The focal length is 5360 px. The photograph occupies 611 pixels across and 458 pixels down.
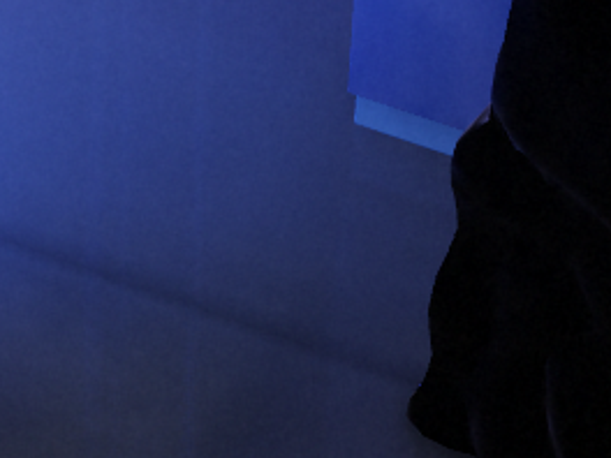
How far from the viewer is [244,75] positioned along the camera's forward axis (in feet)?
10.000

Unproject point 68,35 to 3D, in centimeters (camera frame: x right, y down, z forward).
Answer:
(-13.6, -11.1, 306.5)

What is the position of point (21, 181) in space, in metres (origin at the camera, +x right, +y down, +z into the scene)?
(-0.158, -0.026, 2.978)

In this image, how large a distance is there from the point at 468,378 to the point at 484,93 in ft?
0.657

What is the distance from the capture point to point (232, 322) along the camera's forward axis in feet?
9.534

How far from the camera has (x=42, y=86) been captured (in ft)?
9.954

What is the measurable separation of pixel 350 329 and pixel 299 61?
216 millimetres

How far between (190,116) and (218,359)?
0.628 feet

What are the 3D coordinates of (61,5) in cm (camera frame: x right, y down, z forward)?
(-14.1, -12.9, 308.4)

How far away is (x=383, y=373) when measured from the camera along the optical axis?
2.883 m

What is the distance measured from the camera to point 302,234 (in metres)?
2.957

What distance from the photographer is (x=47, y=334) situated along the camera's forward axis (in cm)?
289.4

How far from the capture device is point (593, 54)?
2586mm

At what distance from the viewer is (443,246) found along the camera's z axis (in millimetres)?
2955

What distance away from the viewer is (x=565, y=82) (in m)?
2.608

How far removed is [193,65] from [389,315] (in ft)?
0.737
